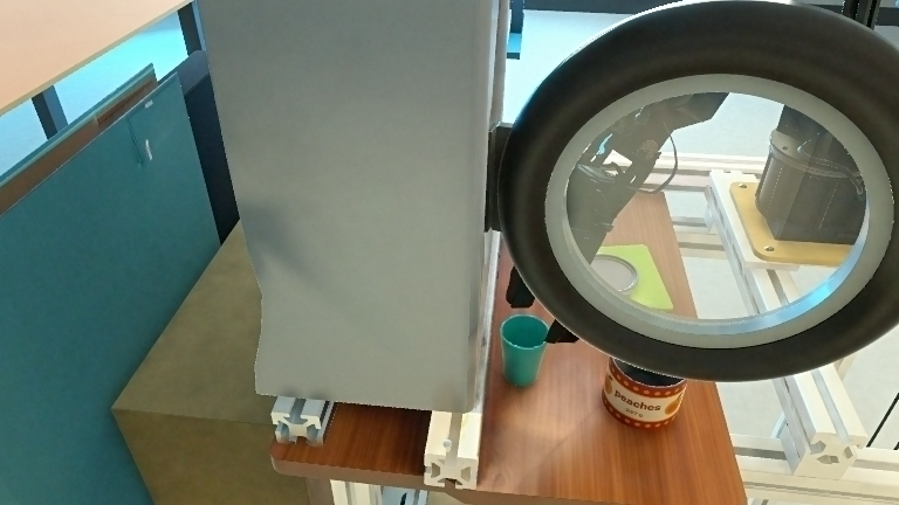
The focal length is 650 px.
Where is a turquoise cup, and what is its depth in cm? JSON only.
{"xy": [526, 366], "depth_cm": 55.2}
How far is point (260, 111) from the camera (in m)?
0.362
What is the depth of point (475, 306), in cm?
43.3
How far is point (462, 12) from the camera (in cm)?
31.7
